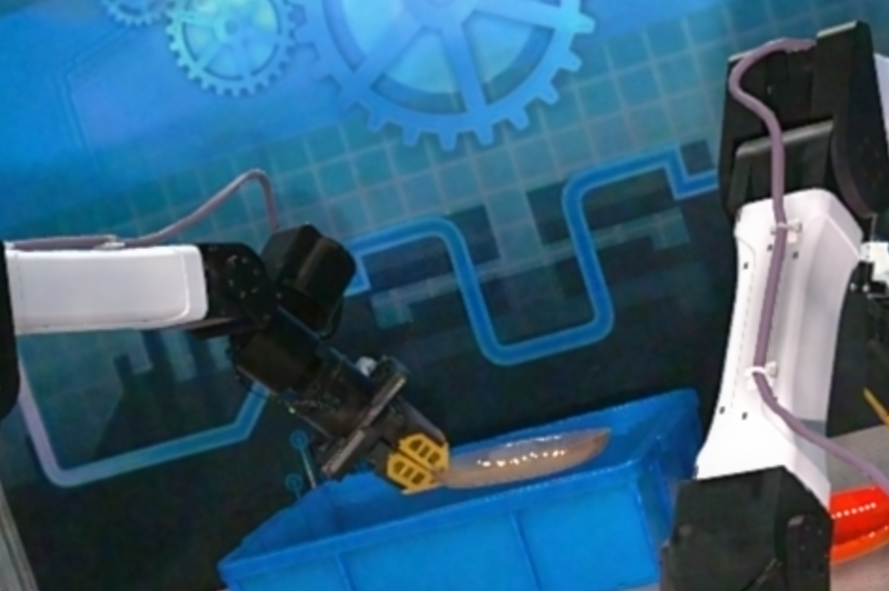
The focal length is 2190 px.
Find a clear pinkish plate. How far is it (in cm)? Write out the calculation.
Position in the image: (530, 460)
Opposite edges: (433, 477), (606, 443)
Span in the image = sqrt((606 - 433)**2 + (477 - 443)**2) = 176 px
Physical span ~ 13.9 cm
Depth = focal length * physical span / span in the image = 2190 * 13.9 / 176 = 173.0 cm
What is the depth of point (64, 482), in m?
2.15
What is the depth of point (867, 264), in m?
1.65
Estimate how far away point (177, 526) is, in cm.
212.7
